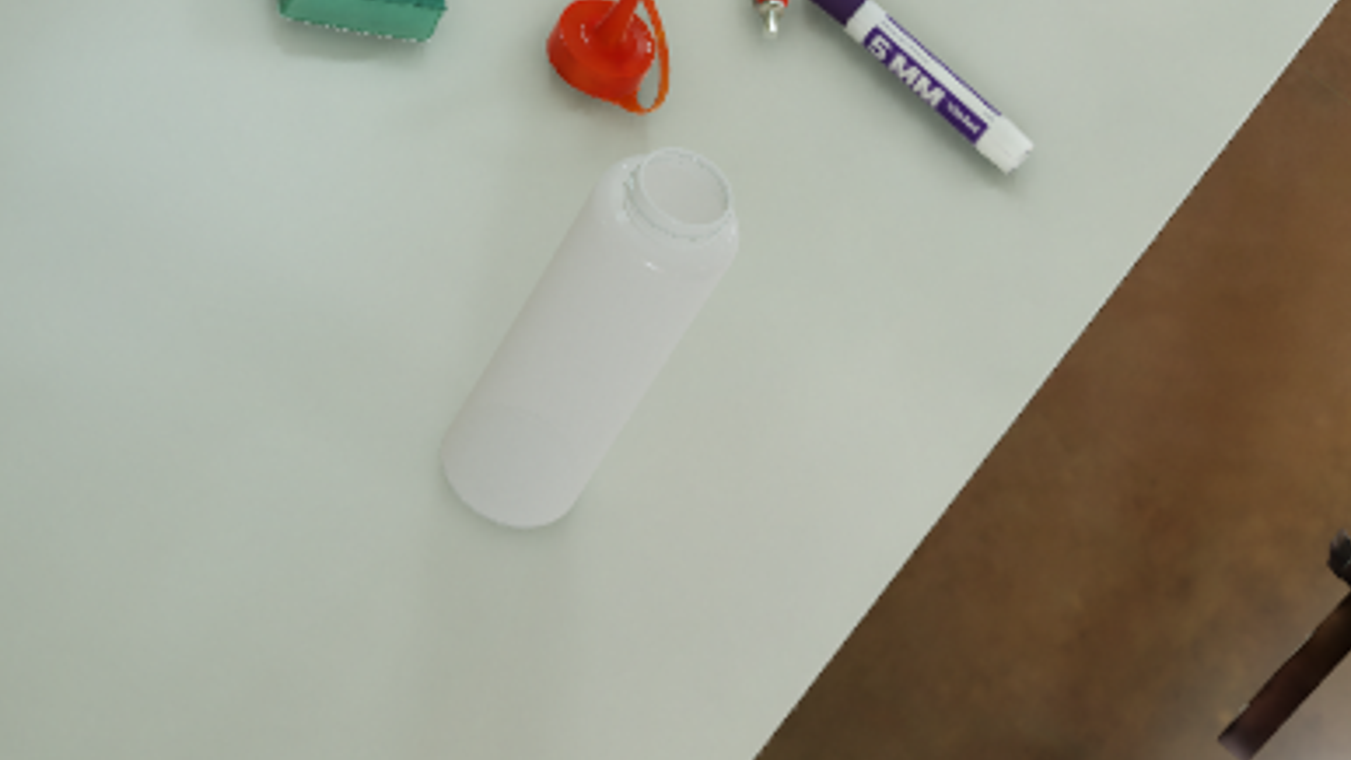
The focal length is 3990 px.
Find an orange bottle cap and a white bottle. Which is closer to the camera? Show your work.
Orange bottle cap: at (589, 57), depth ≈ 156.7 cm
White bottle: at (551, 429), depth ≈ 137.6 cm
Comparison: 137.6 < 156.7
Answer: white bottle
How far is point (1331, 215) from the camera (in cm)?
292.6
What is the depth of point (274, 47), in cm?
151.2
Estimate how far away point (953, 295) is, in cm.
159.7
